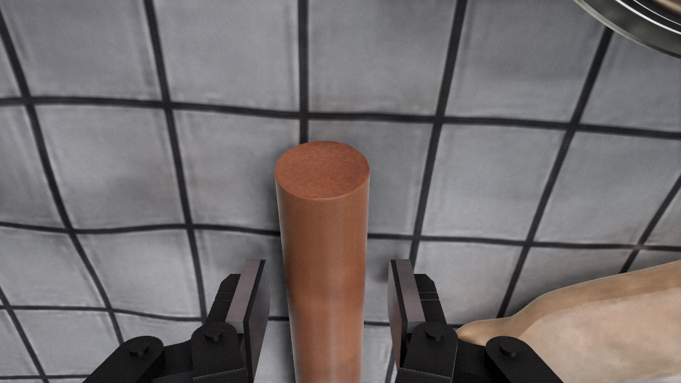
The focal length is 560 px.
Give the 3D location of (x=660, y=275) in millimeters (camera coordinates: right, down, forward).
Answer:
(104, 27, 182)

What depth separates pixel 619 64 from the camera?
146 millimetres

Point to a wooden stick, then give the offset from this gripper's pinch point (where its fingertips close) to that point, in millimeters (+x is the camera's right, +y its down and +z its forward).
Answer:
(330, 217), offset (2, -27, -44)

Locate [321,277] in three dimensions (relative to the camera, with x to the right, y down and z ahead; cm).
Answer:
(-0.5, 2.5, 16.1)

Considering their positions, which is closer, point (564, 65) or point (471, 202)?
point (564, 65)

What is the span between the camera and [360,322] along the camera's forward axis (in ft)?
0.610

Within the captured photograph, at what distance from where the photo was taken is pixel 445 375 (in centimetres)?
13.4

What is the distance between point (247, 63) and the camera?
14.5 centimetres

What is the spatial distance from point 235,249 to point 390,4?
0.100m

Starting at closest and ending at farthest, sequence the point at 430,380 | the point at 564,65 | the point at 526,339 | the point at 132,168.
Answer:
the point at 430,380 → the point at 564,65 → the point at 132,168 → the point at 526,339

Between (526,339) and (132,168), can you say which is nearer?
(132,168)

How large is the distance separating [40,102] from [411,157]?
0.105 metres

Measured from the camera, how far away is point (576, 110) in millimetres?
155

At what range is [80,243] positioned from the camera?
187mm

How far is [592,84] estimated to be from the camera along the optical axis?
150 mm

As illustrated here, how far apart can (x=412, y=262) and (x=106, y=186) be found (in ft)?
0.340

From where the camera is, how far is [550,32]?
0.141 m

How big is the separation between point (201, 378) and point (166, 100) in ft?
0.246
